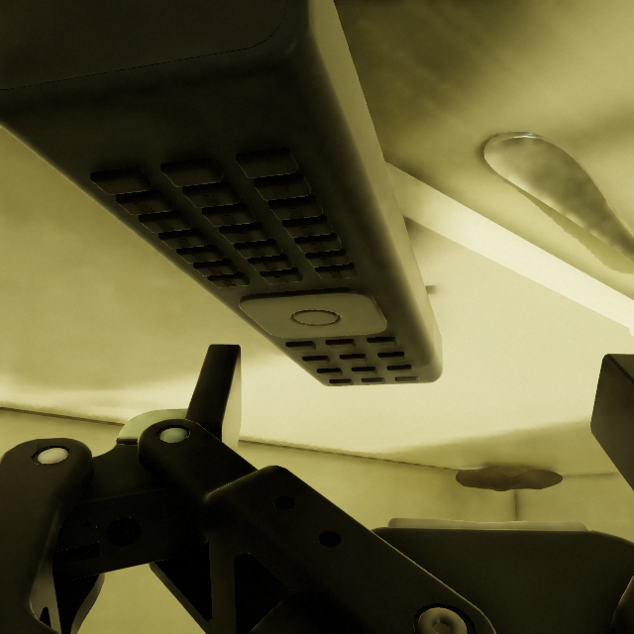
Query: Next: depth of the utensil near x=530, y=173 minus depth of point x=516, y=45.
a) 8.5 centimetres
b) 2.0 centimetres
c) 1.0 centimetres
d) 4.1 centimetres
Result: d) 4.1 centimetres
Query: What's the depth of point x=202, y=229 in this frame?
a) 3.5 centimetres
b) 6.7 centimetres
c) 12.9 centimetres
Result: c) 12.9 centimetres
Query: Could you figure out which of point x=34, y=235 and point x=391, y=367 is farther away?
a) point x=34, y=235
b) point x=391, y=367
Result: b) point x=391, y=367
Query: Tell me: point x=61, y=516 or point x=434, y=363, which is nearer the camera?
a) point x=434, y=363
b) point x=61, y=516
Result: b) point x=61, y=516
Query: What distance is point x=448, y=256 from the camera at?
a) 38.6 centimetres
b) 19.5 centimetres
c) 151.3 centimetres
d) 76.4 centimetres
Result: b) 19.5 centimetres
